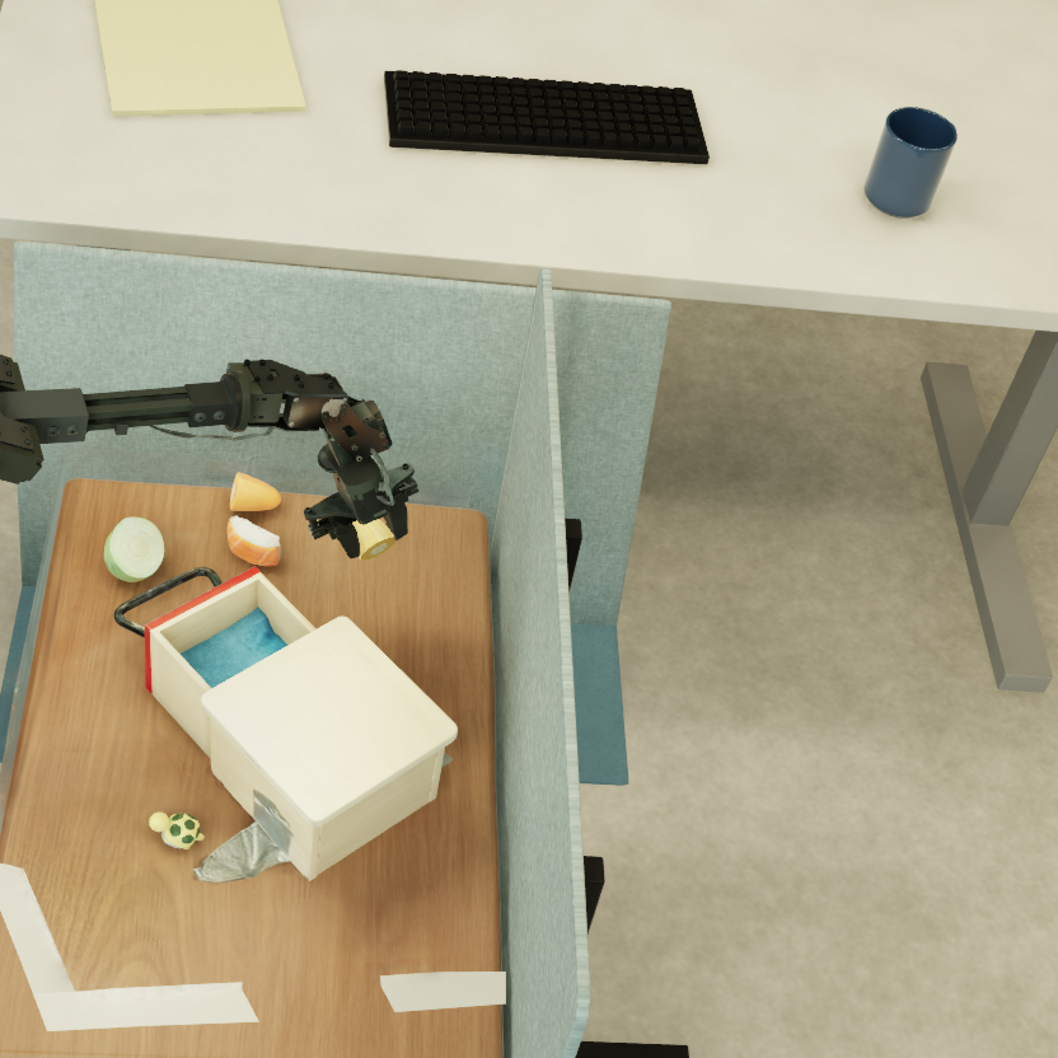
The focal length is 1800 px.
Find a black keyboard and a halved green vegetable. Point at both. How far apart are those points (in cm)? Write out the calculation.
Black keyboard: at (546, 121), depth ~ 200.5 cm
Halved green vegetable: at (125, 561), depth ~ 157.3 cm
Offset across the image ~ 62.7 cm
Depth offset = 200.5 - 157.3 = 43.2 cm
Straight-line distance = sqrt(offset across the image**2 + depth offset**2) = sqrt(62.7**2 + 43.2**2) = 76.1 cm
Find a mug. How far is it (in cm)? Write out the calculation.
Location: (894, 164)
Opposite edges: (890, 216), (928, 109)
Size in pixels = sqrt((928 - 890)**2 + (216 - 109)**2) = 114 px
True size ~ 12.2 cm
Distance = focal length * true size / size in pixels = 1800 * 12.2 / 114 = 192.6 cm
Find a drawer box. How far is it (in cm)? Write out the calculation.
Location: (349, 714)
Opposite edges: (240, 671), (357, 848)
Size in pixels = sqrt((357 - 240)**2 + (848 - 671)**2) = 212 px
True size ~ 17.0 cm
Distance = focal length * true size / size in pixels = 1800 * 17.0 / 212 = 144.3 cm
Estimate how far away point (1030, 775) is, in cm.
245.1
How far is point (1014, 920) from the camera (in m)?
2.295
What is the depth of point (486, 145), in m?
1.977
